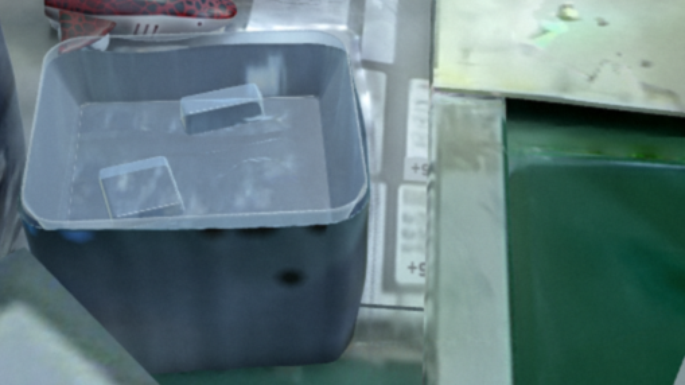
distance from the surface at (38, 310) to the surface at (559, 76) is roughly 63.4 centimeters
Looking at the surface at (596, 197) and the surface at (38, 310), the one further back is the surface at (596, 197).
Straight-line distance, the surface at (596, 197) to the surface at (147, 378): 57.8 centimeters.
